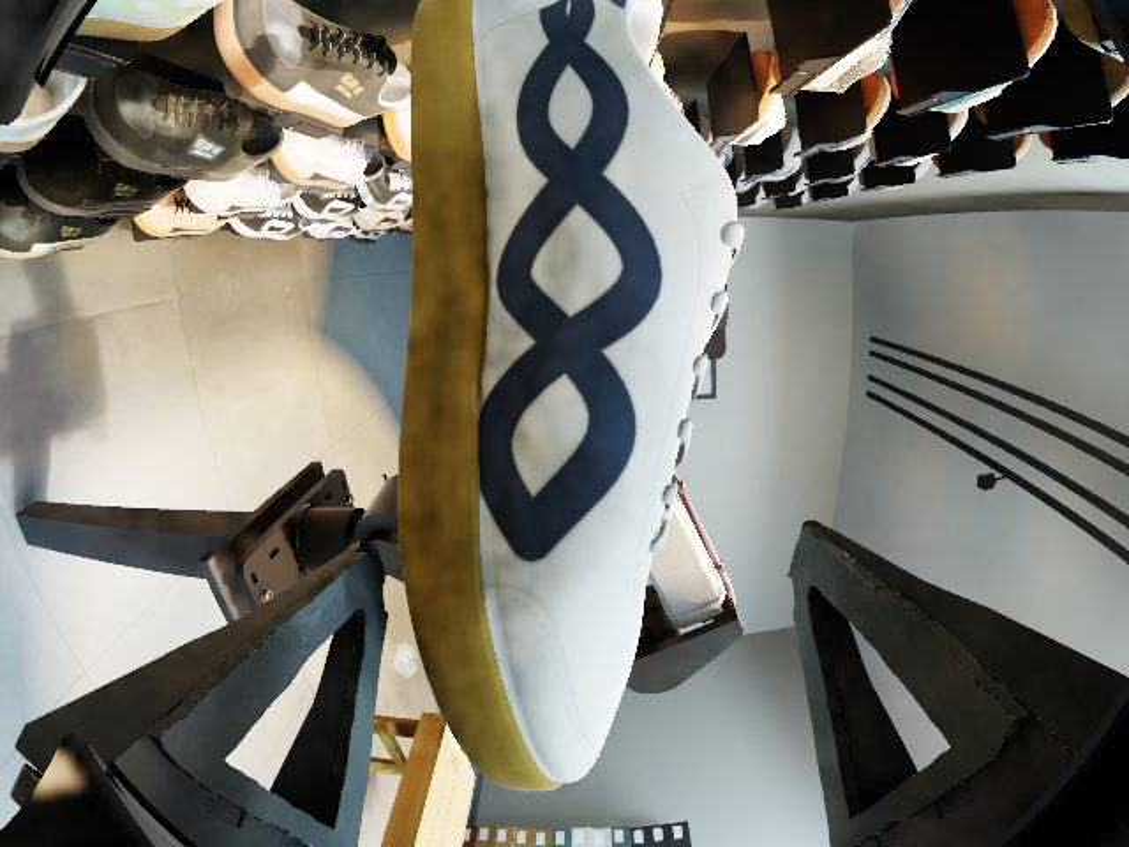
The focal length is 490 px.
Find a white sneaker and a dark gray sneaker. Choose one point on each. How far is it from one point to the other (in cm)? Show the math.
White sneaker: pixel (597, 170), depth ~ 10.5 cm
Dark gray sneaker: pixel (306, 71), depth ~ 28.4 cm
Difference across the image ~ 31.5 cm
Depth difference = 28.4 - 10.5 = 17.9 cm
Distance = sqrt(difference across the image**2 + depth difference**2) = sqrt(31.5**2 + 17.9**2) = 36.2 cm
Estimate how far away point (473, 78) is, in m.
0.110
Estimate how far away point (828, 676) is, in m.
0.074
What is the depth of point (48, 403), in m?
0.514
